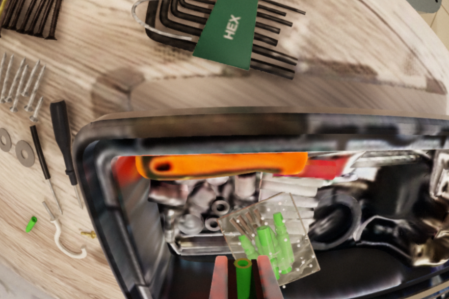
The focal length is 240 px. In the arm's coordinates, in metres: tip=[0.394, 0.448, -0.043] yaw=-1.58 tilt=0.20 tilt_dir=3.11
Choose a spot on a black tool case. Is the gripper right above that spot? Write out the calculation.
Black tool case: at (152, 264)
Where the gripper would land: (238, 231)
Error right in the picture ≈ -0.044 m
Error up in the picture ≈ -0.013 m
Picture right, in the arm's axes = (cos(yaw), sin(yaw)) = (cos(-1.58), sin(-1.58)) = (-0.009, -1.000)
Picture up, in the arm's axes = (-sin(yaw), cos(yaw)) = (1.000, -0.009)
Move = error right × picture right + error up × picture up = -0.044 × (-0.009, -1.000) + (-0.013) × (1.000, -0.009) = (-0.013, 0.044) m
Target = tip + move = (0.394, 0.448) + (-0.013, 0.044) = (0.381, 0.492) m
Distance to move = √((-0.013)² + 0.044²) = 0.046 m
Lined up (within 0.02 m)? 0.046 ≥ 0.02, so no
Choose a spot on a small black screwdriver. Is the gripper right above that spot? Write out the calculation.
Small black screwdriver: at (32, 131)
Where the gripper would land: (238, 231)
Error right in the picture ≈ -0.150 m
Error up in the picture ≈ 0.045 m
Picture right, in the arm's axes = (cos(yaw), sin(yaw)) = (cos(-1.58), sin(-1.58)) = (-0.009, -1.000)
Picture up, in the arm's axes = (-sin(yaw), cos(yaw)) = (1.000, -0.009)
Move = error right × picture right + error up × picture up = -0.150 × (-0.009, -1.000) + 0.045 × (1.000, -0.009) = (0.046, 0.150) m
Target = tip + move = (0.394, 0.448) + (0.046, 0.150) = (0.440, 0.598) m
Distance to move = √(0.046² + 0.150²) = 0.157 m
Lined up (within 0.02 m)? 0.157 ≥ 0.02, so no
